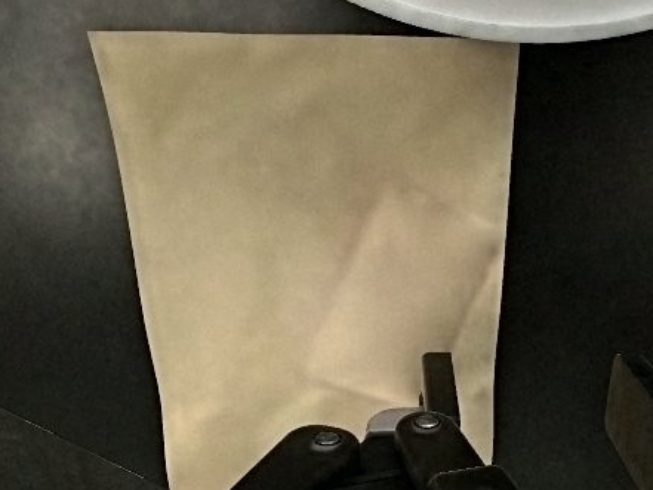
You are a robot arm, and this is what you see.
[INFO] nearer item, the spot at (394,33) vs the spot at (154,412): The spot at (394,33).
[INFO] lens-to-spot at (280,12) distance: 18.3 centimeters.
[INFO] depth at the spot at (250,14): 18.4 centimeters.
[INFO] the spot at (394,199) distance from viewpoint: 18.8 centimeters.
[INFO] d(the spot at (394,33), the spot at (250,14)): 3.6 centimeters.
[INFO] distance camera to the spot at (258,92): 18.6 centimeters.
